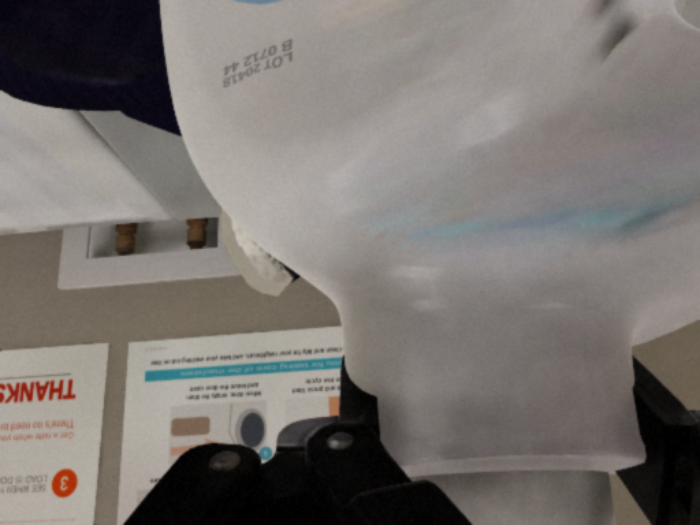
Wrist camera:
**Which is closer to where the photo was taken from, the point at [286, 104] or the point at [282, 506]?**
the point at [282, 506]

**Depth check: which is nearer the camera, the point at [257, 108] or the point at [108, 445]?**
the point at [257, 108]

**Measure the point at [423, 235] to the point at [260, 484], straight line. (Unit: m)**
around 0.051 m

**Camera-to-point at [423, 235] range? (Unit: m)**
around 0.130 m

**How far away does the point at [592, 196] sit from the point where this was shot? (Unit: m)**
around 0.127 m

